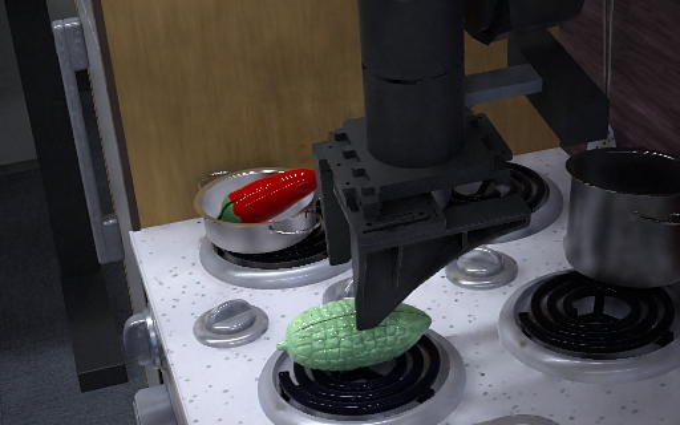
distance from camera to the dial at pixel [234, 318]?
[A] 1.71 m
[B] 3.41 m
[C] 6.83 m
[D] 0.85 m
[D] 0.85 m
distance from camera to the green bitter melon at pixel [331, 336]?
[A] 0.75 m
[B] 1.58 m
[A] 0.75 m
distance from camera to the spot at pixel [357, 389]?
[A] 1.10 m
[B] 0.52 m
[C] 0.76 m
[C] 0.76 m
